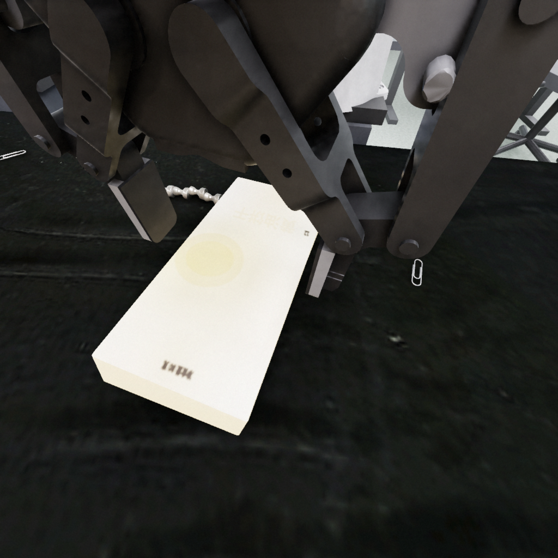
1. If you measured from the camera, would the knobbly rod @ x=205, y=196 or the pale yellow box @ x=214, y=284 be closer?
The pale yellow box
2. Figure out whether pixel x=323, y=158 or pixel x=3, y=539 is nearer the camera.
Pixel x=323, y=158
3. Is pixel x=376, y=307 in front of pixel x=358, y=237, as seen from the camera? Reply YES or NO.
NO
